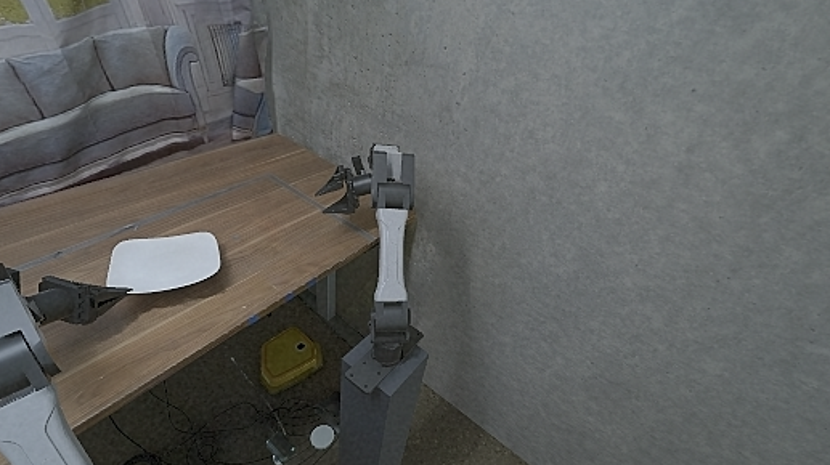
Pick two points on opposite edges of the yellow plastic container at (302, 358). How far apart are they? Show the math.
True size ≈ 24.0 cm
Opposite edges: (274, 336), (301, 381)
Apparent size = √((301 − 274)² + (381 − 336)²) = 52 px
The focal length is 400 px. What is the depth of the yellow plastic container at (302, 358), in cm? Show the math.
Depth = focal length × true size / apparent size = 400 × 24.0 / 52 = 184.6 cm
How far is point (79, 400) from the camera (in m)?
0.711
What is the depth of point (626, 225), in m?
0.967
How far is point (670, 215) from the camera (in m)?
0.900
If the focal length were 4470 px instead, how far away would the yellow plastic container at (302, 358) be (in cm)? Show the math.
Depth = focal length × true size / apparent size = 4470 × 24.0 / 52 = 2063.1 cm
